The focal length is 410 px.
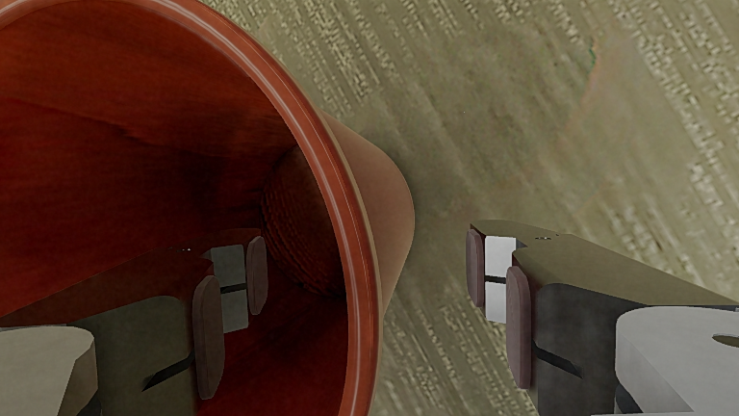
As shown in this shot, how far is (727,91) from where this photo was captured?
0.358 metres

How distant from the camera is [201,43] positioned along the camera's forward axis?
208 millimetres

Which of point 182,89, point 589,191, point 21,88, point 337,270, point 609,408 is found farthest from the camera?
point 337,270

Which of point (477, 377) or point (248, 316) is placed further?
point (477, 377)

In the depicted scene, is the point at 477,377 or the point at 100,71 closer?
the point at 100,71

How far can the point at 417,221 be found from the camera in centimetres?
45.6

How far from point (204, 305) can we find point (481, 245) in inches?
4.06

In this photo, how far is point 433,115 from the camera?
17.26 inches

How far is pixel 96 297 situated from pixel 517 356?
0.100 metres

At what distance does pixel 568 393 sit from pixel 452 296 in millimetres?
372

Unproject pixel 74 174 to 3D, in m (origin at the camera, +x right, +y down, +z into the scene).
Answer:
(-0.220, -0.025, 0.304)

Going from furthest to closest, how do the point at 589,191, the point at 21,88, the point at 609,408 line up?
the point at 589,191 → the point at 21,88 → the point at 609,408

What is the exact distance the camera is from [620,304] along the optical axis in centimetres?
7.6

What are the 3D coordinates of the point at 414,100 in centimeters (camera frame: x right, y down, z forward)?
(4.9, -11.7, 44.3)

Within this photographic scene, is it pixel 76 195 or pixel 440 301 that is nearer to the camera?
pixel 76 195

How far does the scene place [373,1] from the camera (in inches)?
17.55

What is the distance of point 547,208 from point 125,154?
0.389 metres

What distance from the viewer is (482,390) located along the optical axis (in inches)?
17.80

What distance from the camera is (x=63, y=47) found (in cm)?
22.3

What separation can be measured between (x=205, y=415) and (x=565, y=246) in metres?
0.293

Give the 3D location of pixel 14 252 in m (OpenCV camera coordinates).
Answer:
(-0.246, 0.031, 0.284)

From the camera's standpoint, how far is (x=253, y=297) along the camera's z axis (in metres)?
0.160

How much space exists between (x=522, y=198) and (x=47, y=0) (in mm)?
392
